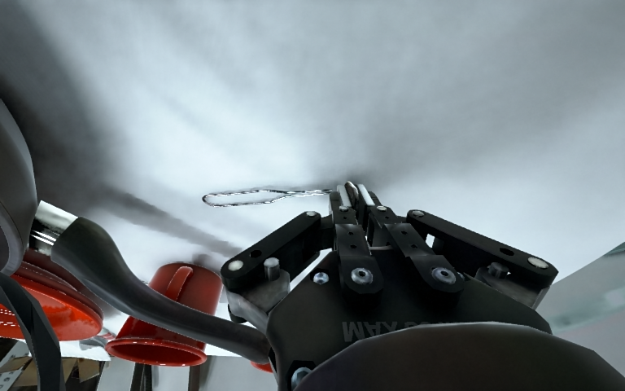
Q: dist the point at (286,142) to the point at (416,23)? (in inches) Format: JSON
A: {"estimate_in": 3.7}
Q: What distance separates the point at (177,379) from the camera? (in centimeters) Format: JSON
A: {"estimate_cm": 101.2}
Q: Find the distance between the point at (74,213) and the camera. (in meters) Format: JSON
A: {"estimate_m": 0.203}
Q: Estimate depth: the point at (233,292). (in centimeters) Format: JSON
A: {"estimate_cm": 8.2}
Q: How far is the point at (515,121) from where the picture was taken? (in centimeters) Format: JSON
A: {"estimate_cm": 14.1}
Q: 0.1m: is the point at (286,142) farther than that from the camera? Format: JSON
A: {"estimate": true}
